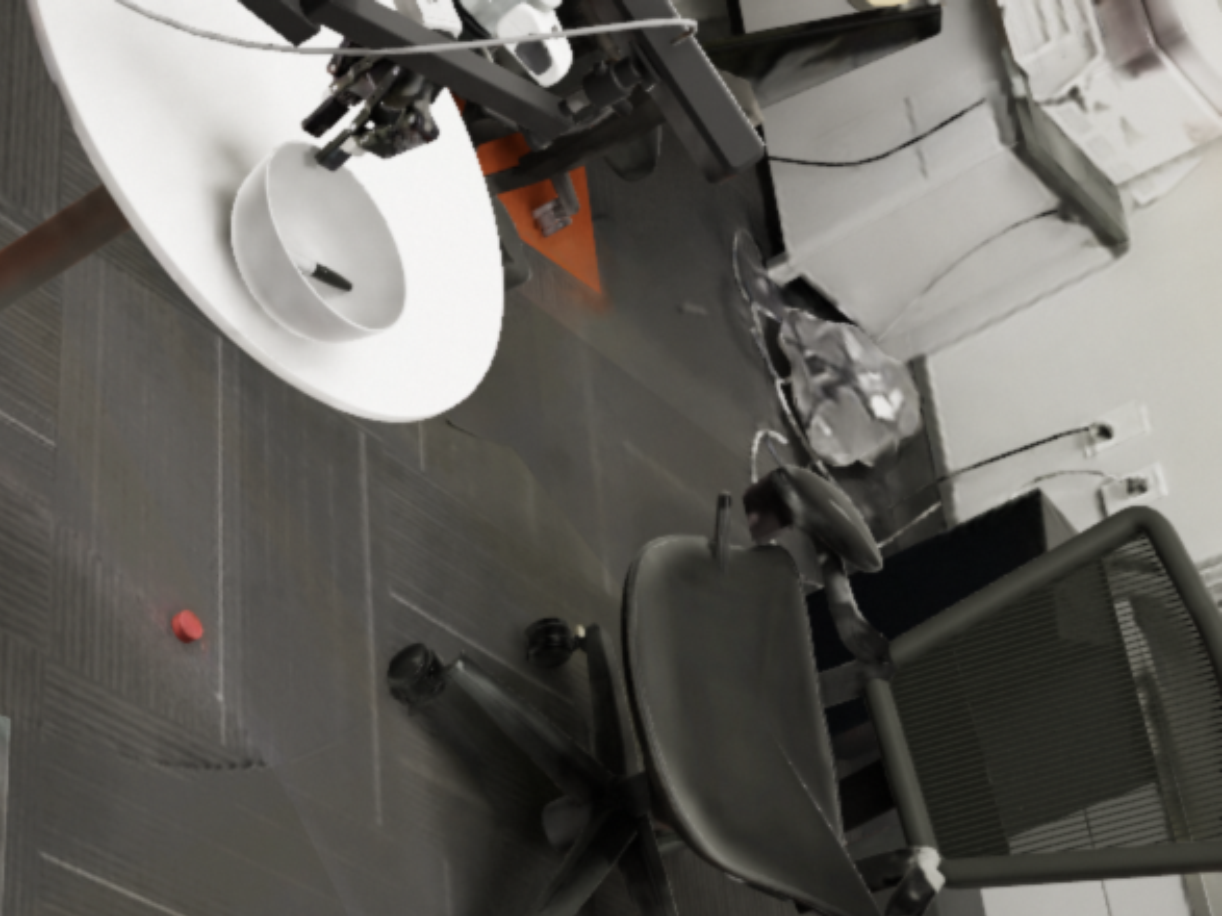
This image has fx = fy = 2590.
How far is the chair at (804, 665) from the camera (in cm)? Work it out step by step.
True size ≈ 54.9 cm
Edges: (804, 468), (804, 913)
Size in pixels = 913 - 468 = 445 px
Depth = focal length × true size / size in pixels = 2590 × 54.9 / 445 = 319.5 cm
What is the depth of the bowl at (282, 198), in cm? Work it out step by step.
True size ≈ 16.1 cm
Edges: (267, 154), (359, 338)
Size in pixels = √((359 - 267)² + (338 - 154)²) = 206 px
Depth = focal length × true size / size in pixels = 2590 × 16.1 / 206 = 202.4 cm
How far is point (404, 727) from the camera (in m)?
3.334
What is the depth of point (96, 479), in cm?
303.2
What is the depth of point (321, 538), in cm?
336.1
